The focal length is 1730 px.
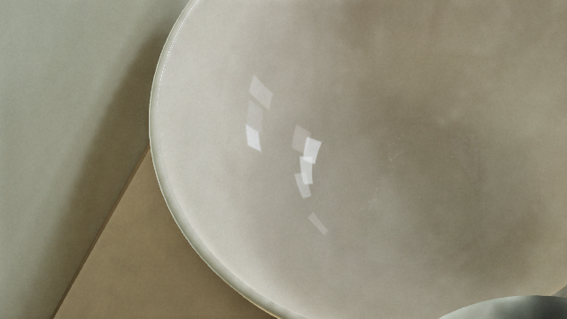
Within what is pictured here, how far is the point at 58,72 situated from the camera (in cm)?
43.8

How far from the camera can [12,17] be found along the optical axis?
399 mm

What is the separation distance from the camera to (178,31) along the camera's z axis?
473mm

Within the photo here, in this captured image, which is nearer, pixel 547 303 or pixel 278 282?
pixel 547 303

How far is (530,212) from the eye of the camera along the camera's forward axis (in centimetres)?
48.8

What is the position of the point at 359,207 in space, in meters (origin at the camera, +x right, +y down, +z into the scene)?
(0.022, 0.014, 0.502)

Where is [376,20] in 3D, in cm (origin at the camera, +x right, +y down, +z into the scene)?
(2.8, -4.1, 50.9)

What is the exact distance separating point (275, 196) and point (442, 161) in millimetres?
52

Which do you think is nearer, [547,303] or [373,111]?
[547,303]

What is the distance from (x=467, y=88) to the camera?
1.671ft

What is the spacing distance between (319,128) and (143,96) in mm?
53

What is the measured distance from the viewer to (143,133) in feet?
1.70

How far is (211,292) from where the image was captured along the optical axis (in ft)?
1.64

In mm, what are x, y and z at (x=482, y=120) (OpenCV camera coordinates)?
(58, -11, 507)

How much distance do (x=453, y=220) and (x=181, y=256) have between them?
0.08 m

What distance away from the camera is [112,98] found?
1.583 ft

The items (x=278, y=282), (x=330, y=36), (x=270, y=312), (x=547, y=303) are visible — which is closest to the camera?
(x=547, y=303)

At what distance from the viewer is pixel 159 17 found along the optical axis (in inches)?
19.45

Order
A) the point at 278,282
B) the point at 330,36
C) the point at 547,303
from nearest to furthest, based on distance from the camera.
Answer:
the point at 547,303 < the point at 278,282 < the point at 330,36

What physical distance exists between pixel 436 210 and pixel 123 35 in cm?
10.5

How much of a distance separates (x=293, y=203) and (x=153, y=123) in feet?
0.19

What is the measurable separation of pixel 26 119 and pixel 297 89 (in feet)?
0.34

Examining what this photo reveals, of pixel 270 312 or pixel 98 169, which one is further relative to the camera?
pixel 98 169
